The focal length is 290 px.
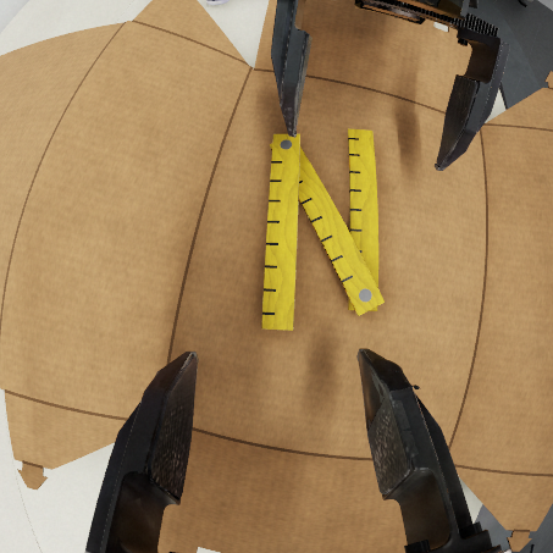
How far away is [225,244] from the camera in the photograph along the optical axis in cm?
15.9

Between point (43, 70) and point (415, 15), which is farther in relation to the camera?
point (43, 70)

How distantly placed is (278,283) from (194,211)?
0.213 ft

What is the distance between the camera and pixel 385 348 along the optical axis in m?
0.15

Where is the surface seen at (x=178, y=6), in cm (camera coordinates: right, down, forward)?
(-7.5, -19.9, 13.7)

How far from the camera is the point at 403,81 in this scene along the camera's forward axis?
161mm

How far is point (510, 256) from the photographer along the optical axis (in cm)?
14.4

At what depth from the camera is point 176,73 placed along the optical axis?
0.483 ft

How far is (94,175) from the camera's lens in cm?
13.0

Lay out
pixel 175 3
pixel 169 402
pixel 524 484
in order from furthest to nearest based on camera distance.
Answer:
pixel 175 3, pixel 524 484, pixel 169 402

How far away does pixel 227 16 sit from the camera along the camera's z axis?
18.6 cm

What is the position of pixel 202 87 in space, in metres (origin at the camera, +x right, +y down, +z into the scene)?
(-0.050, -0.124, 0.156)

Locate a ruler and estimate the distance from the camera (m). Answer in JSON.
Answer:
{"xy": [321, 211], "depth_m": 0.152}

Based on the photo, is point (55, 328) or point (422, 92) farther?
point (422, 92)

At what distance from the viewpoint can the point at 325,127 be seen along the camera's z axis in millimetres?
166

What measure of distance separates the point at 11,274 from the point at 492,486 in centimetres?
31.5

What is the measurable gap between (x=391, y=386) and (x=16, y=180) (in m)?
0.21

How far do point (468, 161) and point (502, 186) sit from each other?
0.101ft
